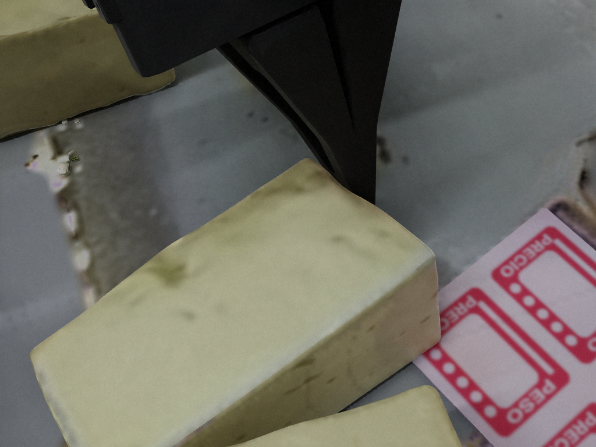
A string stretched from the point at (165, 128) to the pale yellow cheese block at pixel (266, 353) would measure 15.2 cm.
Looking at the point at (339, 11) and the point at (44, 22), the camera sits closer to the point at (339, 11).
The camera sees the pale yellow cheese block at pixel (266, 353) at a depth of 20.9 cm.
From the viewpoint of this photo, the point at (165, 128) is 33.3 cm away.
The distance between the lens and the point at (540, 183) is 30.7 cm.
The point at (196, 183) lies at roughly 31.8 cm from the camera.
